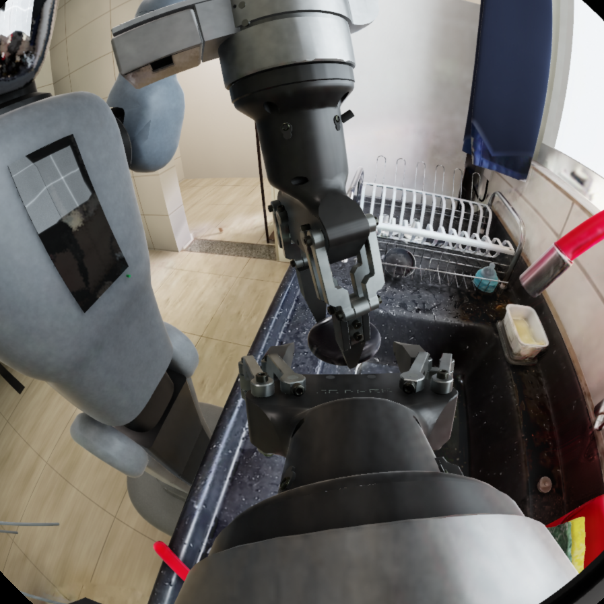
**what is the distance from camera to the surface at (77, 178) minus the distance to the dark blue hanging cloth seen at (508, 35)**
-15.1 cm

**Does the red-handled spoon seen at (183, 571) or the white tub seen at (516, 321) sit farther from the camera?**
the white tub

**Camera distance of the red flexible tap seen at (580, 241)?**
14.5 cm

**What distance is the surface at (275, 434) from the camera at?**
10.4 cm

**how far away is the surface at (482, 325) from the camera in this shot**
53.1 cm

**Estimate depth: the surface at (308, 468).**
6.2 cm

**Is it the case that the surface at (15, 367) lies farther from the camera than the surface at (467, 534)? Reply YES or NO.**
YES

